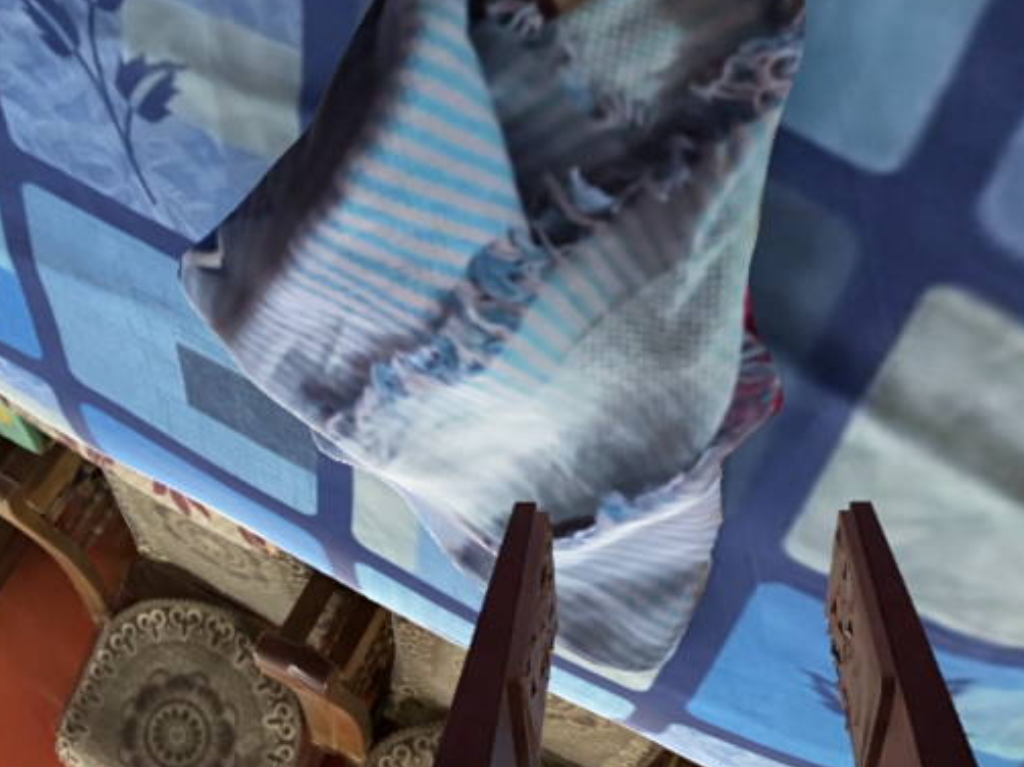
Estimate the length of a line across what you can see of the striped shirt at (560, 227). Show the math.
True size ≈ 17.4 cm
Endpoints: (326, 88), (766, 349)
Size in the image = √((766 - 326)² + (349 - 88)²) = 512 px
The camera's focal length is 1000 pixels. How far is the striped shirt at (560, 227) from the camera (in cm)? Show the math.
Distance from the camera = focal length · true size / size in the image = 1000 · 17.4 / 512 = 34.0 cm
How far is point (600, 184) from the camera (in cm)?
32.4
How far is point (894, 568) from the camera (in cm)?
14.1
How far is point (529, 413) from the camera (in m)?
0.38
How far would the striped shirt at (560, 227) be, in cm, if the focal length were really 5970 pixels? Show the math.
Distance from the camera = focal length · true size / size in the image = 5970 · 17.4 / 512 = 202.9 cm
